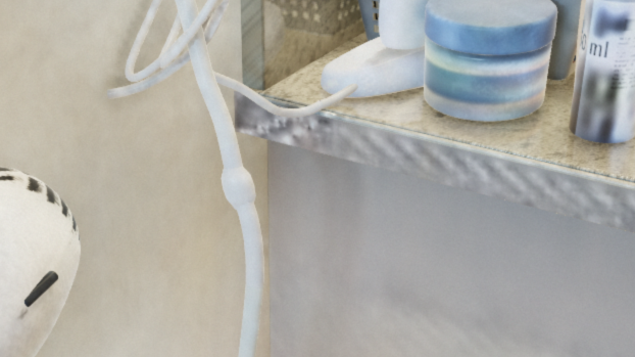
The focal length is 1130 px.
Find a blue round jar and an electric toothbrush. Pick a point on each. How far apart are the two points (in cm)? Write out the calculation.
Blue round jar: pixel (491, 88), depth ≈ 60.4 cm
Electric toothbrush: pixel (409, 4), depth ≈ 63.4 cm
Gap in the image plane ≈ 6.3 cm
Depth gap = 63.4 − 60.4 = 3.0 cm
Total distance = √(gap in the image plane² + depth gap²) = √(6.3² + 3.0²) = 7.0 cm
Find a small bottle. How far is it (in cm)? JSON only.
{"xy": [617, 110], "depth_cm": 57.8}
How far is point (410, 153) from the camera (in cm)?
61.7
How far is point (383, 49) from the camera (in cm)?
66.6
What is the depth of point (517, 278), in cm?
65.2
